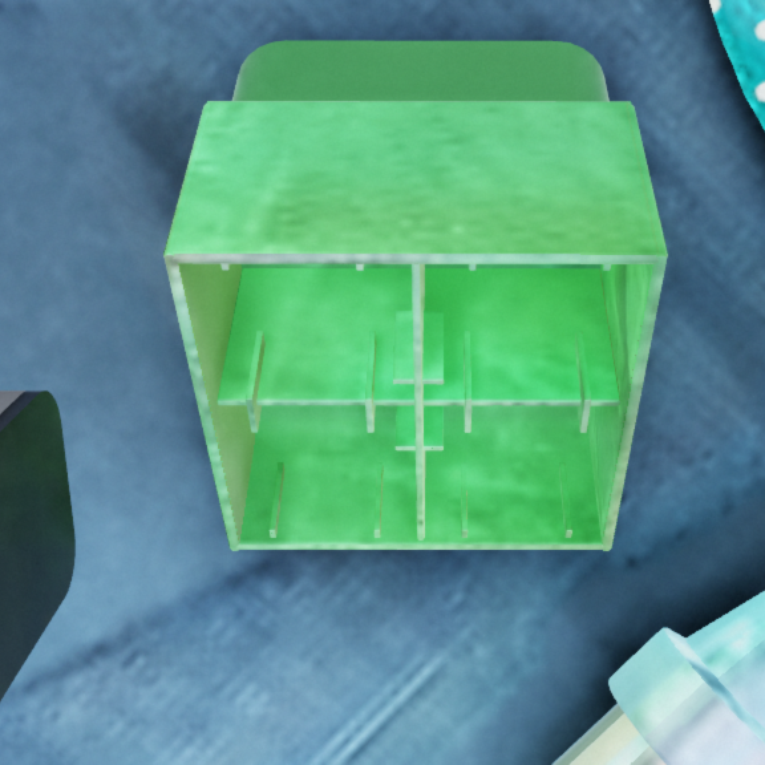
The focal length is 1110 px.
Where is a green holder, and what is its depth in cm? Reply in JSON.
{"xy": [369, 319], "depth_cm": 17.4}
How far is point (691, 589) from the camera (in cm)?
20.3
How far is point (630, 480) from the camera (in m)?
0.20
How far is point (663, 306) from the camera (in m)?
0.20
